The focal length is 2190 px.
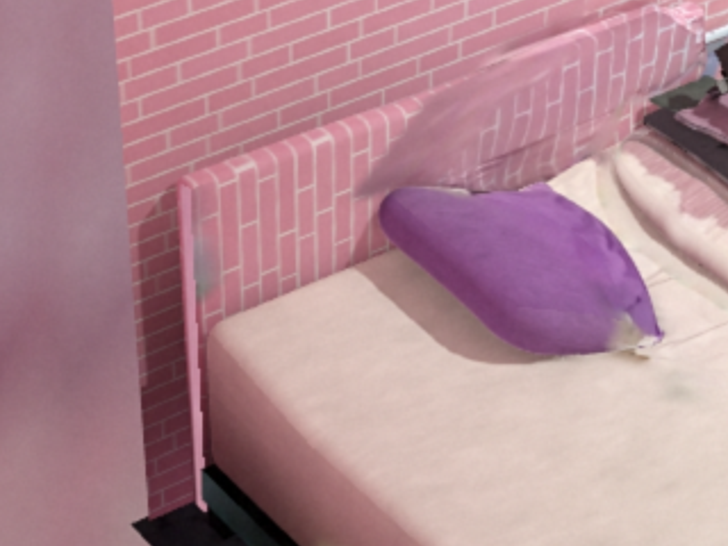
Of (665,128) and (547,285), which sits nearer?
(547,285)

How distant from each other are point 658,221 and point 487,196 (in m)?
0.380

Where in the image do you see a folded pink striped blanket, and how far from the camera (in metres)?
(672, 189), 4.568 metres

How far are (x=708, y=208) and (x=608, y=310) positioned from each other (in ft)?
1.201

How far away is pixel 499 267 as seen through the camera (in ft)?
14.046

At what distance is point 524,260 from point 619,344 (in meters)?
0.251

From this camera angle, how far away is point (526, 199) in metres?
4.482

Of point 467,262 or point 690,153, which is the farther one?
point 690,153

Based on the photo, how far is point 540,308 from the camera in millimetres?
4246

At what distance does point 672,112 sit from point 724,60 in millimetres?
166

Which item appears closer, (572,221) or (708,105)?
(572,221)

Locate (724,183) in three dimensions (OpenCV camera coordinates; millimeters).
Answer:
(746, -186, 4558)

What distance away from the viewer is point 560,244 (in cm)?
437.2

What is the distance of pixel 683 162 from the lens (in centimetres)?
461.6

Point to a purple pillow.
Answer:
[528, 280]

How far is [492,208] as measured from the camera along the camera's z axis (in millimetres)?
4436

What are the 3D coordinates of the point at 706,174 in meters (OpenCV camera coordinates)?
(0.713, -0.206, 4.582)

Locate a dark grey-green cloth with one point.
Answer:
(674,101)

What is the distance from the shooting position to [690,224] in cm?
451.8

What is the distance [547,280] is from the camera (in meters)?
4.286
